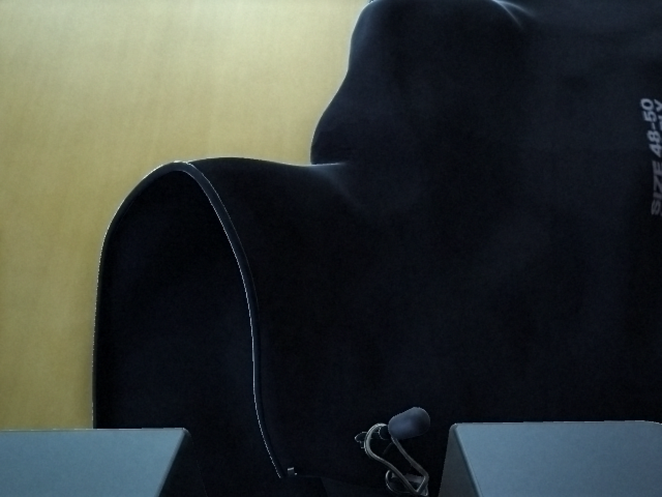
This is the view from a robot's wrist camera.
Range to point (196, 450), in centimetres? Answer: Roughly 20.3 centimetres.
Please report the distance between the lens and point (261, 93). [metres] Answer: It's roughly 0.280 metres from the lens.
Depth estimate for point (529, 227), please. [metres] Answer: 0.213 metres or so.
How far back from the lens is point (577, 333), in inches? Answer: 8.0 inches from the camera.
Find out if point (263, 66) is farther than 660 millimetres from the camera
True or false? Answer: False
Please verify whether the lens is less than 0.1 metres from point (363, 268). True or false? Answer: False
